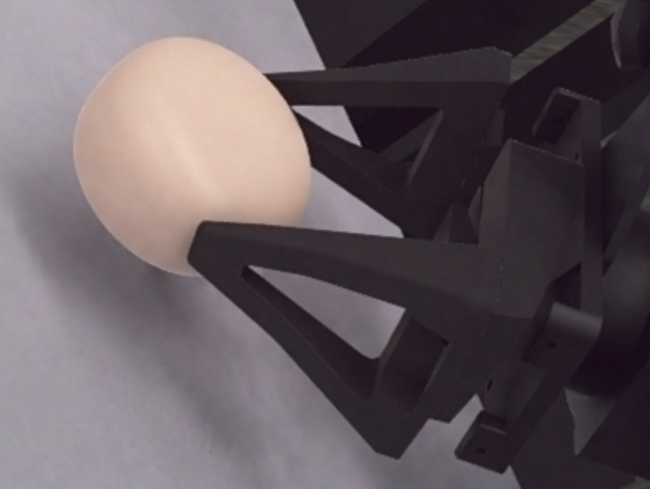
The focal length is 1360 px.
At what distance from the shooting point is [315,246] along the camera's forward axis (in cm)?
35.0

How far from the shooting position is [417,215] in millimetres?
440

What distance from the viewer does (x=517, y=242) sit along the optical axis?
0.355 m

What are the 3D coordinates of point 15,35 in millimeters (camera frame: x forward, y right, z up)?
(444, -103, 69)

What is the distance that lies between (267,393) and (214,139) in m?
0.116

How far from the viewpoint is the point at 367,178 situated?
0.431 m

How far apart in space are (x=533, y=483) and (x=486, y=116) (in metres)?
0.780

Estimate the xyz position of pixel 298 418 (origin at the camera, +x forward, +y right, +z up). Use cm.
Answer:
(45.4, -0.9, -5.7)

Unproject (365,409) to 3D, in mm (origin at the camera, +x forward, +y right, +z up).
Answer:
(370, 11, -44)

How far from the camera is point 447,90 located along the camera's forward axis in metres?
0.406

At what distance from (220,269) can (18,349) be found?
66 millimetres

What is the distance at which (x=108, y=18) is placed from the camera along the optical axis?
1.587 ft

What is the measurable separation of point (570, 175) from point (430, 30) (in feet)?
2.207

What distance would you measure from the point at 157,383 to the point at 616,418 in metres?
0.134

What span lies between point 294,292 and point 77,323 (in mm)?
103

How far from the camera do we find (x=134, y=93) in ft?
1.189

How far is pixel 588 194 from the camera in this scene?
1.243 ft

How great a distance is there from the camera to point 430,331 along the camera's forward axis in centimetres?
35.4
